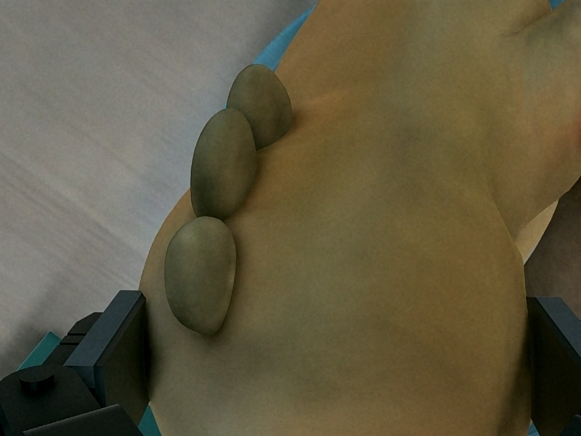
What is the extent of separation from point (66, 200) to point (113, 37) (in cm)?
9.9

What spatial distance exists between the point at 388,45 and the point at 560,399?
8.4 centimetres

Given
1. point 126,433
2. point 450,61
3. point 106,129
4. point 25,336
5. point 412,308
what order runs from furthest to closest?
point 25,336 > point 106,129 > point 450,61 > point 412,308 > point 126,433

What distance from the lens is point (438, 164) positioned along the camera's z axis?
130 mm

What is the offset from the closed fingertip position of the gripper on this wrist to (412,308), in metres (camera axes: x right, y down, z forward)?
(0.010, -0.009, -0.036)

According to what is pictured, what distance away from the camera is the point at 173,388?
131 millimetres

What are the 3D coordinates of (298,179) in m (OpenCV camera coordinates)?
(0.001, -0.007, 0.131)

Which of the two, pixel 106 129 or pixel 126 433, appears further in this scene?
pixel 106 129

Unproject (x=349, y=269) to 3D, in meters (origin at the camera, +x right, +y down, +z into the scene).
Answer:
(0.010, 0.009, 0.116)

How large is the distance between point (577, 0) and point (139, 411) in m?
0.140

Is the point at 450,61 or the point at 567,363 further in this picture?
the point at 450,61

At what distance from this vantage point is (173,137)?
0.399 metres

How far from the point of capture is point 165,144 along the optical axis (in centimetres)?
40.0

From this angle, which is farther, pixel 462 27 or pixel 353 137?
pixel 462 27

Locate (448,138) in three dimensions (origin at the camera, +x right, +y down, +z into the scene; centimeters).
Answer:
(3.1, -1.5, 13.5)

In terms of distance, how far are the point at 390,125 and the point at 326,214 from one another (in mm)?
24

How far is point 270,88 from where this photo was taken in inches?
5.76

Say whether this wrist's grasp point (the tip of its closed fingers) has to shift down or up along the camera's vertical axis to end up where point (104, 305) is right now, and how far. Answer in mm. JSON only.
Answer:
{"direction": "down", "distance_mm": 29}

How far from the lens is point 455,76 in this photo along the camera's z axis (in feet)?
0.497

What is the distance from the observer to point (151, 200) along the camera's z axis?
1.342 feet

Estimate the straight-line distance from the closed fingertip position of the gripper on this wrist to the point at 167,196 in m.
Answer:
0.271

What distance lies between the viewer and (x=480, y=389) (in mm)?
116

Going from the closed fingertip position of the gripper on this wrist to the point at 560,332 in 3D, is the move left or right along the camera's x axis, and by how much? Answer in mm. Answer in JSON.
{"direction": "right", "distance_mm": 39}

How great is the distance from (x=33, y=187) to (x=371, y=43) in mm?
301

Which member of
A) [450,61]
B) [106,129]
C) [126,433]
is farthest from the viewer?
[106,129]

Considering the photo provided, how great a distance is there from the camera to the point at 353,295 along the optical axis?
4.54 inches

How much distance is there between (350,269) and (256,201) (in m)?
0.025
